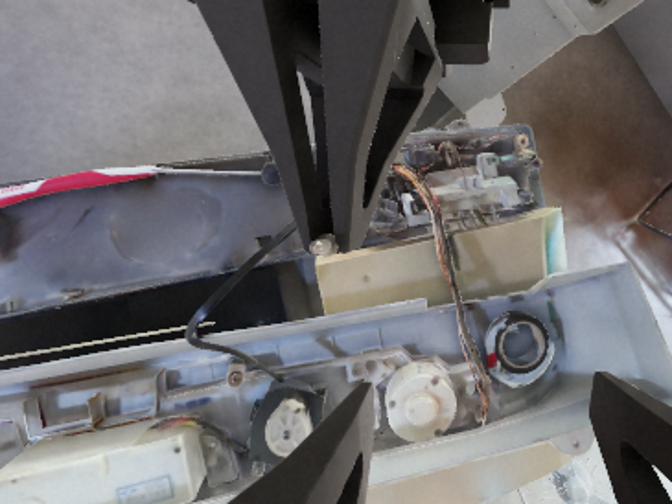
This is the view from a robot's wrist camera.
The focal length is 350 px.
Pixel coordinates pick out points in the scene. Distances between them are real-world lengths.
1. Distance, the spot at pixel 394,427 to the spot at pixel 369,164? Round it.
9 inches
2. Distance, the spot at pixel 505,267 to the spot at pixel 387,107? Round it.
10 inches
3. Distance, the spot at pixel 288,149 to the spot at pixel 551,370? Round it.
13 inches
